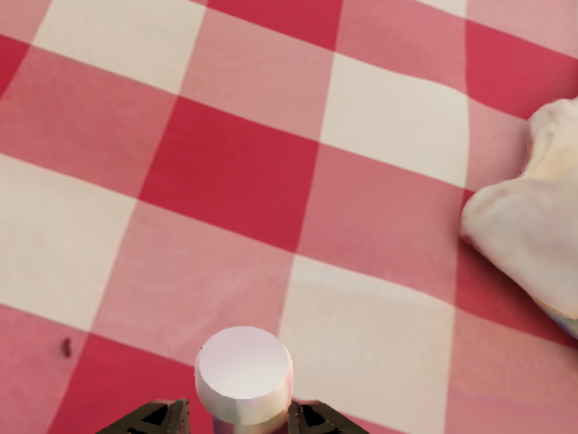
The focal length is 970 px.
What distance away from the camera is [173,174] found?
0.884ft

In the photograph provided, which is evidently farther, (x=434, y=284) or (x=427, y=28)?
(x=427, y=28)

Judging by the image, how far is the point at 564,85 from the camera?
0.343 meters

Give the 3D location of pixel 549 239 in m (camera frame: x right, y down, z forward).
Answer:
(0.070, 0.006, 0.263)

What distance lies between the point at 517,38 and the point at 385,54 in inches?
2.26

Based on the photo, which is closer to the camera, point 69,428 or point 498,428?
point 69,428

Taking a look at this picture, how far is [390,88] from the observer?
12.50 inches

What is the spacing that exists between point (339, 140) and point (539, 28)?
112 mm

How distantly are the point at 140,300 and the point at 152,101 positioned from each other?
7.1 centimetres

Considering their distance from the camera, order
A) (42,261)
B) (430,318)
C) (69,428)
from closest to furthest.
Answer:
(69,428) < (42,261) < (430,318)

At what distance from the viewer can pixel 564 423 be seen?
24.9cm

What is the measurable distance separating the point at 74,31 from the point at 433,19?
12.8cm

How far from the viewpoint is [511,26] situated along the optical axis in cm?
35.8

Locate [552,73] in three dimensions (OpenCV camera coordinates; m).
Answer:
(0.093, -0.051, 0.346)

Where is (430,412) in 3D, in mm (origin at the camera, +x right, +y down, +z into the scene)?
(35, 49, 240)

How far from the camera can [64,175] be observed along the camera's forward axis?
259mm

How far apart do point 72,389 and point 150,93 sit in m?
0.102

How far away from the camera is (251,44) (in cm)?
31.4

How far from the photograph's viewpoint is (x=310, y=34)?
325 millimetres

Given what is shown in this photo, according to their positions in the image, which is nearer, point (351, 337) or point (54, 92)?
point (351, 337)

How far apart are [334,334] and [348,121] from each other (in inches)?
3.16

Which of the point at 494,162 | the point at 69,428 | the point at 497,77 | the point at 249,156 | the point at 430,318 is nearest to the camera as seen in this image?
the point at 69,428

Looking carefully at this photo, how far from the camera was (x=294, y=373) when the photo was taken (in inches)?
9.36
